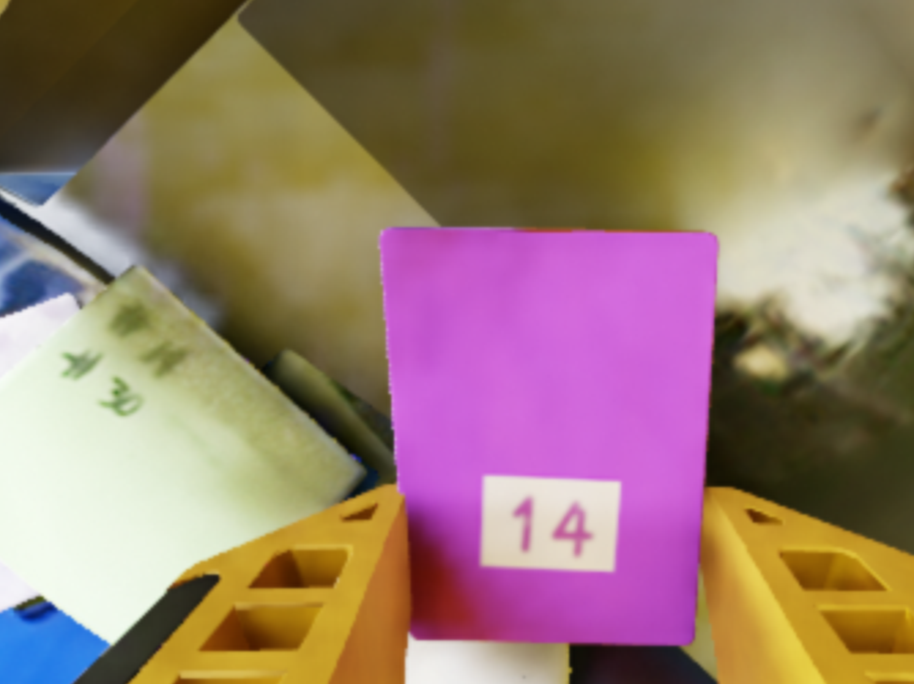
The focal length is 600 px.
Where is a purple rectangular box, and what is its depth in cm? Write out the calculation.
Pixel: (526, 346)
Edge pixels: (394, 433), (705, 438)
Size in the image = √((705 − 394)² + (438 − 433)²) = 311 px
Actual size ≈ 5.1 cm
Depth = focal length × actual size ÷ size in the image = 600 × 5.1 ÷ 311 = 9.8 cm
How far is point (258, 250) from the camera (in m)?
0.152
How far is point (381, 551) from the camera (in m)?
0.082
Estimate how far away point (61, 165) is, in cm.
14.9
